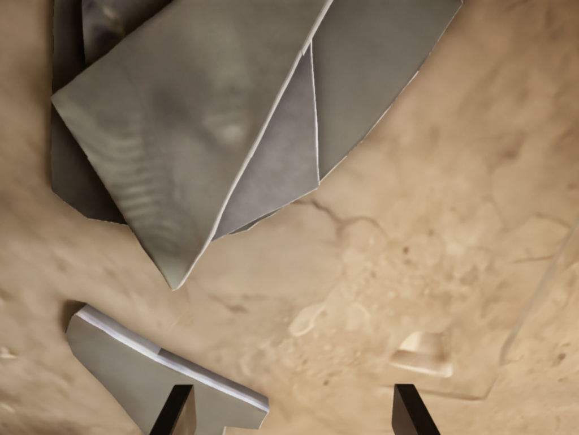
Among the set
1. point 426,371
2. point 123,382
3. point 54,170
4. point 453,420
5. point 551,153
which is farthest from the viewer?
point 453,420

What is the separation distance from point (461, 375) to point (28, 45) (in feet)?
1.518

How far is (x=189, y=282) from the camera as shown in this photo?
0.855 feet

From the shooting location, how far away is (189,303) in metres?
0.267

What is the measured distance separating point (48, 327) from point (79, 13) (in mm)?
263

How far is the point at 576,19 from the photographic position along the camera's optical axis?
8.00 inches

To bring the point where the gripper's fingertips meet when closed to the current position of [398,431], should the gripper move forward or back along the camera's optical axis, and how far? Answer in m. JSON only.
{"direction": "back", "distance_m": 0.019}

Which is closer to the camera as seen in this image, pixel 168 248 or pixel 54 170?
pixel 168 248

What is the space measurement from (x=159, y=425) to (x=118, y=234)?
7.14 inches

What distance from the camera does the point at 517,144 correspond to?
22.9cm

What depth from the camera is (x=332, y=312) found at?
0.895 ft

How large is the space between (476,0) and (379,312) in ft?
0.826

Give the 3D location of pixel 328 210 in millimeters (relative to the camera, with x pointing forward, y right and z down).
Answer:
(242, 33, -6)

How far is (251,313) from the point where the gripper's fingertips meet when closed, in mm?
138

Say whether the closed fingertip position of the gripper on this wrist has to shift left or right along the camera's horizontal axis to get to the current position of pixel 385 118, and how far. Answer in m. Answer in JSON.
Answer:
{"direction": "right", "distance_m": 0.071}

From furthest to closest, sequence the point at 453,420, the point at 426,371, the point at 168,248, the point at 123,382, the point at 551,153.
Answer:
the point at 453,420, the point at 426,371, the point at 123,382, the point at 551,153, the point at 168,248

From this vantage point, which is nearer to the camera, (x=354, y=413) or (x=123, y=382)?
(x=123, y=382)

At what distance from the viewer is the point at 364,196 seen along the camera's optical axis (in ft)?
0.784

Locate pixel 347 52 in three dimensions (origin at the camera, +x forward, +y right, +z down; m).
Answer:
(0.189, 0.037, -0.106)

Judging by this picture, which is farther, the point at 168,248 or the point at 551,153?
the point at 551,153

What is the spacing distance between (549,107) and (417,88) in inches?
4.06

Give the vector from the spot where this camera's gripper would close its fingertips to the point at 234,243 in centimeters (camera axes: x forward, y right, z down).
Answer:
(11.0, -4.9, -5.5)

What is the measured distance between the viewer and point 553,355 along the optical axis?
11.56 inches

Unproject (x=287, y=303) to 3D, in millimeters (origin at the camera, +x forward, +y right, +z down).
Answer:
(269, -2, 79)

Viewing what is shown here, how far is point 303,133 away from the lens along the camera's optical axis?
18.4cm

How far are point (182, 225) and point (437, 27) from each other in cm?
20.3

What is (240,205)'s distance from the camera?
0.198 m
